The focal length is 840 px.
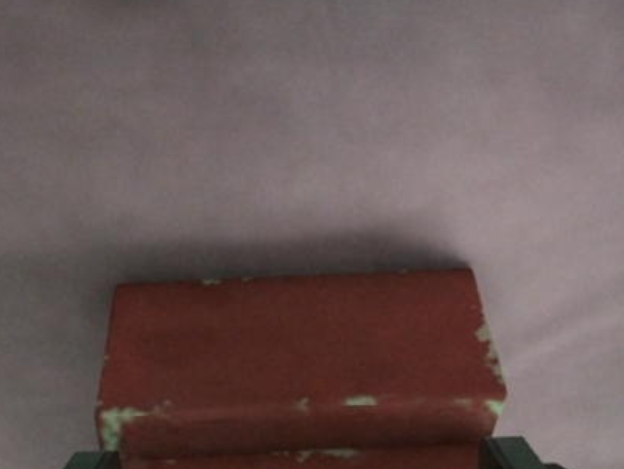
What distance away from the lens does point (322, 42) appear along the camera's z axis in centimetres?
21.7

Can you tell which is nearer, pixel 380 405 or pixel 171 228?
pixel 380 405

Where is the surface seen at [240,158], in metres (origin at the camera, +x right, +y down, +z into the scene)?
(-0.020, -0.022, 0.239)

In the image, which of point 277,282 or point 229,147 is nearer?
point 229,147

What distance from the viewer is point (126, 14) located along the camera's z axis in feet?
0.687

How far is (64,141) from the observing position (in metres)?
0.233

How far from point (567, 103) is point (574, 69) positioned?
1.1 centimetres

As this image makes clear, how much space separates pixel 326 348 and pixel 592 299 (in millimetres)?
99

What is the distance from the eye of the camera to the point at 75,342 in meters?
0.286

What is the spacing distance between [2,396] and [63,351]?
0.035 metres

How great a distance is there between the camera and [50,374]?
0.297 meters

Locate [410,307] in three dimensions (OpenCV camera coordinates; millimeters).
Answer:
(30, 22, 255)

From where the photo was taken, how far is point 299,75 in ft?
0.730

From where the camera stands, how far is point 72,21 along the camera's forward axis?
21.0 centimetres

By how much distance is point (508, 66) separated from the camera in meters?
0.223

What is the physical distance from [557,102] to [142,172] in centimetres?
11.7

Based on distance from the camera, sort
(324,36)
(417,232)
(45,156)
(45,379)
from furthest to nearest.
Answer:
(45,379)
(417,232)
(45,156)
(324,36)
